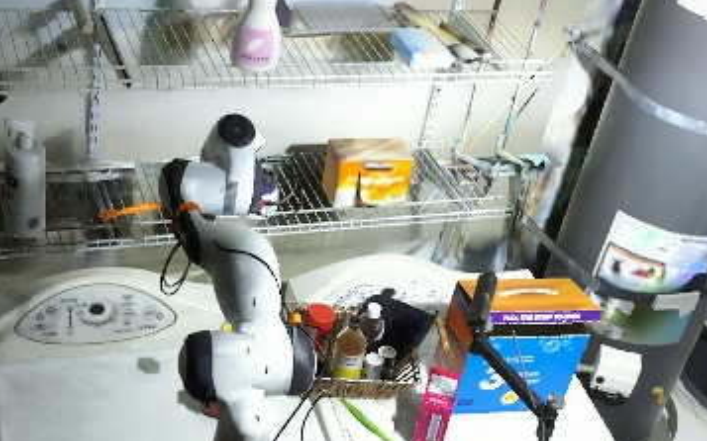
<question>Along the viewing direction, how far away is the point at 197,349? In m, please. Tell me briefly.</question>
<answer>1.70 meters from the camera.</answer>
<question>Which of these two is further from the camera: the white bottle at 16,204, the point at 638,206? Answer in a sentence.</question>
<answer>The farther one is the point at 638,206.</answer>
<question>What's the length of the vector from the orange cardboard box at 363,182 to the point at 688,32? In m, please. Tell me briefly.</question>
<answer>Somewhere around 0.80 meters.</answer>
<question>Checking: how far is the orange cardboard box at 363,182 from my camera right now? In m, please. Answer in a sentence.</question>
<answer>The depth is 2.55 meters.</answer>
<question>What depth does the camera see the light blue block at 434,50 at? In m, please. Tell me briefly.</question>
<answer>Maybe 2.42 meters.</answer>
